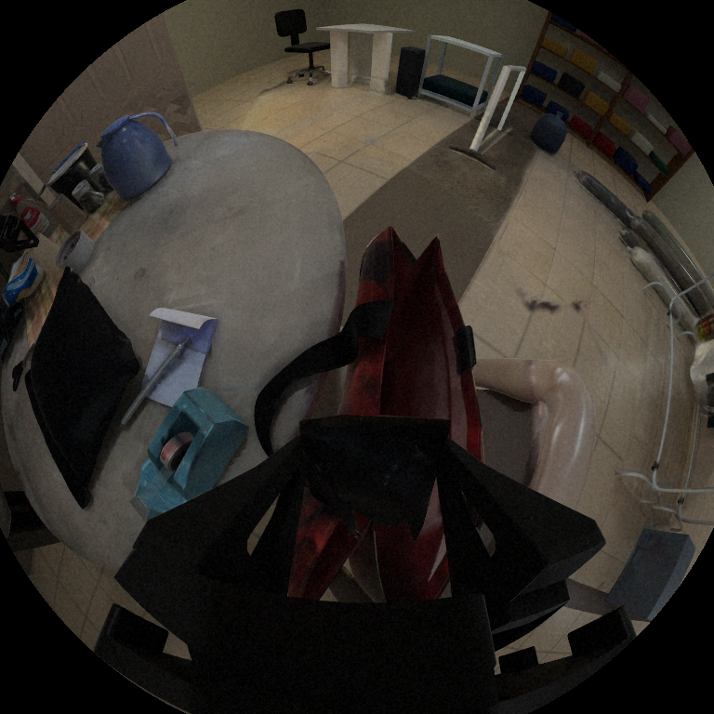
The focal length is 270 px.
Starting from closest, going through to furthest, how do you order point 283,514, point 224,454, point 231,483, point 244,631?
point 244,631 < point 231,483 < point 283,514 < point 224,454

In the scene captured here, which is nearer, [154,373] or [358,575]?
[358,575]

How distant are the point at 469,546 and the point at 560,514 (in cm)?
4.8

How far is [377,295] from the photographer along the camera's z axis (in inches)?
9.87

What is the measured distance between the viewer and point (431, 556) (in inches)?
7.56

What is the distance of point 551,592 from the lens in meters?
0.04

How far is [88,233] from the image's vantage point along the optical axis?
34.8cm

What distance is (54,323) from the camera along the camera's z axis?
22.4 cm

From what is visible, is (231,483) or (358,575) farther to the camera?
(358,575)

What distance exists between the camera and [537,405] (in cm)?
27.4

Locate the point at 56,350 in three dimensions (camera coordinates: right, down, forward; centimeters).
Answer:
(-41.8, -1.0, 21.1)

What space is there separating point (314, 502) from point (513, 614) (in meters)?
0.19

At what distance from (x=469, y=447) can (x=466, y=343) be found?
0.09 metres

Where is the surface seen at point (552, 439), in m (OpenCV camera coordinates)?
(0.204, 0.086, 0.225)

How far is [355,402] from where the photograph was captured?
247 millimetres

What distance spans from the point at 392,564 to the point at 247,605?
0.28 metres

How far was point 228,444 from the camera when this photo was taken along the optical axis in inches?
9.10
